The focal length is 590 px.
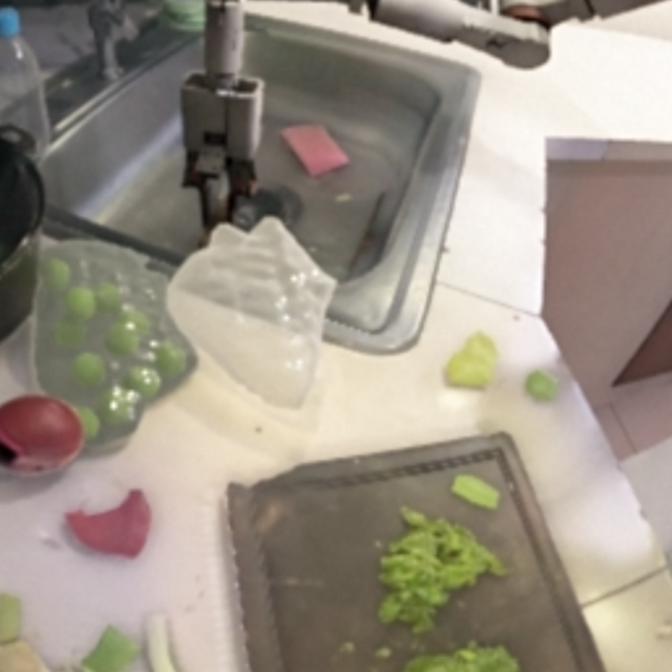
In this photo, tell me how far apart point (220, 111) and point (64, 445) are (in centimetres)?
39.4

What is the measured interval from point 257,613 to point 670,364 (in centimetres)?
156.9

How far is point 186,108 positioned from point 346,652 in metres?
0.53

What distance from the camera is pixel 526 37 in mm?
562

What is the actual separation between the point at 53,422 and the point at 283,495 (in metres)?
0.15

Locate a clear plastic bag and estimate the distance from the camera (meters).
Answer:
(270, 336), 0.409 meters

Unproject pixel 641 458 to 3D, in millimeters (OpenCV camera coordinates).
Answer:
(574, 253, 1009)

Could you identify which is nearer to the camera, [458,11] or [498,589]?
[498,589]

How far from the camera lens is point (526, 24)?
564mm

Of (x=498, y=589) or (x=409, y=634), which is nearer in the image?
(x=409, y=634)

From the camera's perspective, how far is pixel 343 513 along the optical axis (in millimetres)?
373

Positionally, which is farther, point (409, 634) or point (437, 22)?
point (437, 22)

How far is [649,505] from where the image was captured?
0.94 m

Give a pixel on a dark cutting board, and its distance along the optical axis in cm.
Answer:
[346,519], 37.1 cm

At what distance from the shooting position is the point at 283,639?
0.32 meters

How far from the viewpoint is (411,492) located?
389 mm

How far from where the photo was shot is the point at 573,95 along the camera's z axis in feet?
2.89

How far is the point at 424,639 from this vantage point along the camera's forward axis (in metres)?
0.33

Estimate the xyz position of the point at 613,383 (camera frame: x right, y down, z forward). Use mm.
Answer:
(754, 153, 1501)
